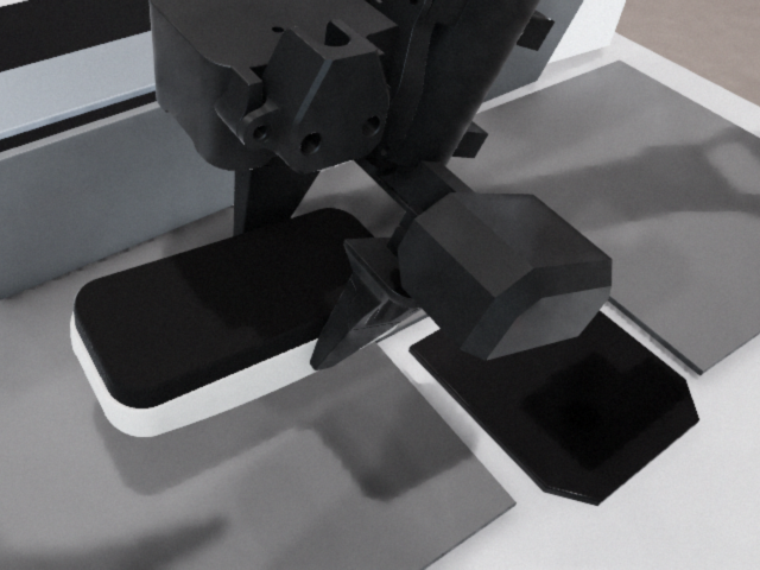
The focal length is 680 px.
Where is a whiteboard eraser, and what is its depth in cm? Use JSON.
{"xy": [211, 353], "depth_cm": 23.7}
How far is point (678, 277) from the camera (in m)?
0.40
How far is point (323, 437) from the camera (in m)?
0.32
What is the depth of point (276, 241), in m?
0.28
